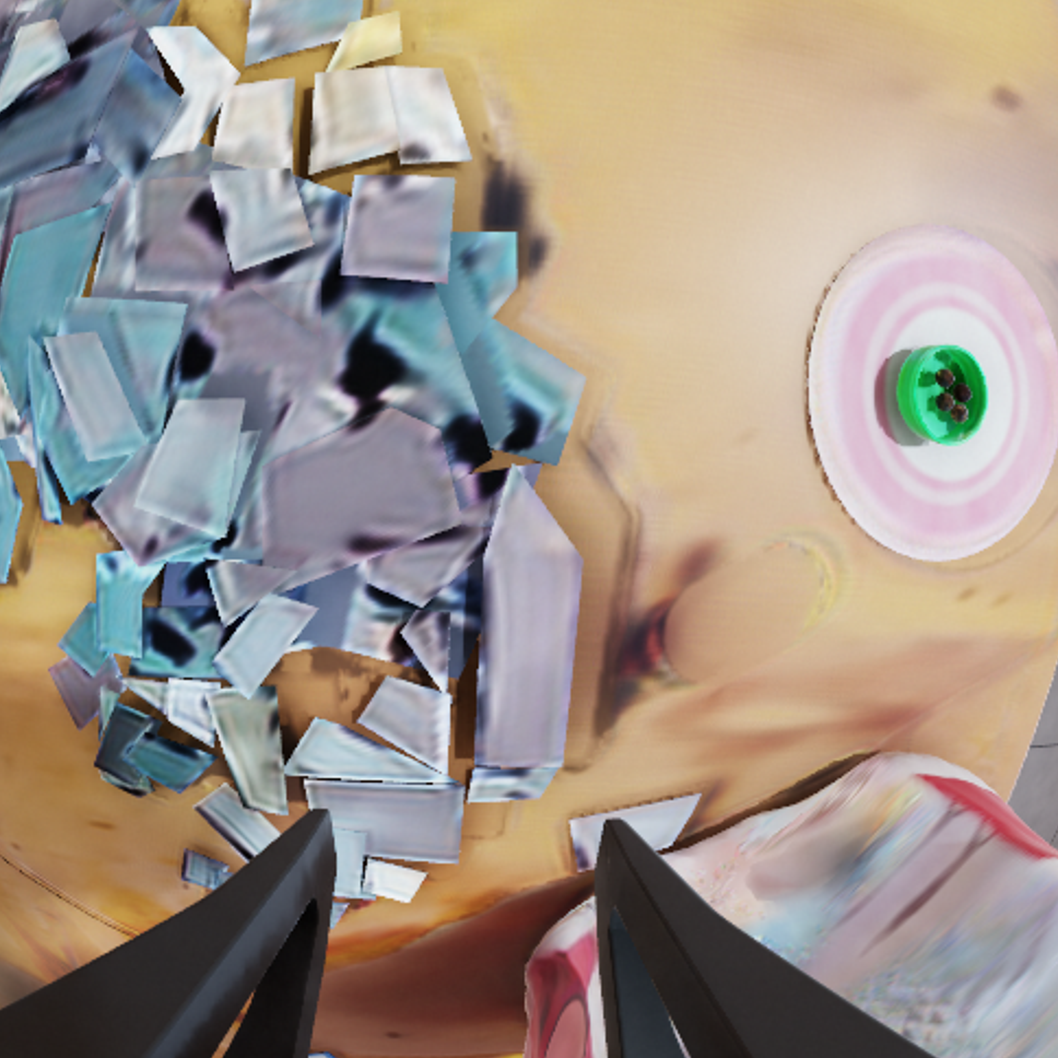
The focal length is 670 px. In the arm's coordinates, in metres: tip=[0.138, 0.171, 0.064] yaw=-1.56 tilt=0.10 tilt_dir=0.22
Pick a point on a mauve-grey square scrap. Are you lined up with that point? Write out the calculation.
Mauve-grey square scrap: at (396, 239)
Going straight down, the gripper lands at: (481, 639)
Gap right in the picture ≈ -0.025 m
Gap up in the picture ≈ 0.108 m
Picture right, in the arm's axes = (cos(yaw), sin(yaw)) = (cos(-1.56), sin(-1.56)) = (0.011, -1.000)
Picture up, in the arm's axes = (-sin(yaw), cos(yaw)) = (1.000, 0.011)
Move = gap right × picture right + gap up × picture up = -0.025 × (0.011, -1.000) + 0.108 × (1.000, 0.011) = (0.108, 0.026) m
Target = tip + move = (0.138, 0.171) + (0.108, 0.026) = (0.246, 0.197) m
Distance to move = √(0.108² + 0.026²) = 0.111 m
Lined up (within 0.02 m)? 0.111 ≥ 0.02, so no
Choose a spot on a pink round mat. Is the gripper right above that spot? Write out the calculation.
Pink round mat: at (866, 427)
Going straight down, the gripper lands at: (481, 639)
Gap right in the picture ≈ 0.111 m
Gap up in the picture ≈ 0.069 m
Picture right, in the arm's axes = (cos(yaw), sin(yaw)) = (cos(-1.56), sin(-1.56)) = (0.011, -1.000)
Picture up, in the arm's axes = (-sin(yaw), cos(yaw)) = (1.000, 0.011)
Move = gap right × picture right + gap up × picture up = 0.111 × (0.011, -1.000) + 0.069 × (1.000, 0.011) = (0.070, -0.110) m
Target = tip + move = (0.138, 0.171) + (0.070, -0.110) = (0.208, 0.061) m
Distance to move = √(0.070² + (-0.110)²) = 0.130 m
Lined up (within 0.02 m)? 0.130 ≥ 0.02, so no
